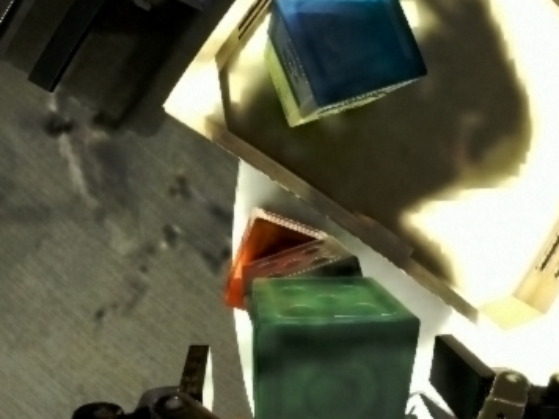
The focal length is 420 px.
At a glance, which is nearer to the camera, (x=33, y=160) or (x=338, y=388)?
(x=338, y=388)

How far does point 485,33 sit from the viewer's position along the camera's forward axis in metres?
0.28

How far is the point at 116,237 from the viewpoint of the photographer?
38.08 inches

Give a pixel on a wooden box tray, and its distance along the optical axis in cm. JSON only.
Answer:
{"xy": [476, 126], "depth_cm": 28.6}

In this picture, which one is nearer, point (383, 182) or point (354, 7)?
point (354, 7)

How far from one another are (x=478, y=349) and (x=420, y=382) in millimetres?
57

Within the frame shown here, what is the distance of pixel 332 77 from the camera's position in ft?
0.56

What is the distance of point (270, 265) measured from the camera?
211mm

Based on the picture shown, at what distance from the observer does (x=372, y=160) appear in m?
0.28

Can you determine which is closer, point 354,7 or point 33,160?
point 354,7

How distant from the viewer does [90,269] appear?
96.9 centimetres

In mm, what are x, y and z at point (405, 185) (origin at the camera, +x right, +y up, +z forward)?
(88, 17, 286)

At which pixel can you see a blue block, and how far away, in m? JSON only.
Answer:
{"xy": [366, 40], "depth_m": 0.170}

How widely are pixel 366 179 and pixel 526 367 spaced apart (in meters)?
0.23

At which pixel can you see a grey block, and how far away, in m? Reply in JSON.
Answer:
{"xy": [302, 264], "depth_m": 0.198}

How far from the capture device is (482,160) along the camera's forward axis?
0.950 ft

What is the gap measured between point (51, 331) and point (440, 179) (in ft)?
3.45

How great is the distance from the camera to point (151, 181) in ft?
3.15

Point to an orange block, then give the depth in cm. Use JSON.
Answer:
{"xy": [272, 237], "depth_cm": 23.1}

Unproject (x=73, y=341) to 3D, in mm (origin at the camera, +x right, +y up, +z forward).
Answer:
(-544, -341, 984)

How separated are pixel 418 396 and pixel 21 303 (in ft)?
3.41
